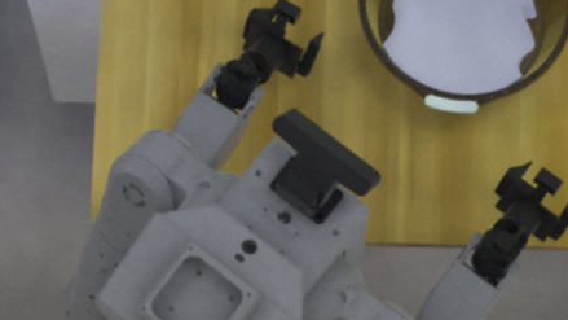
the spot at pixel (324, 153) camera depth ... 3.8 m
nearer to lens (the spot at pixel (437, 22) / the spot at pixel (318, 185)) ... the spot at pixel (318, 185)
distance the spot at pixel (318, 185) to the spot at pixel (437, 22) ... 0.8 m
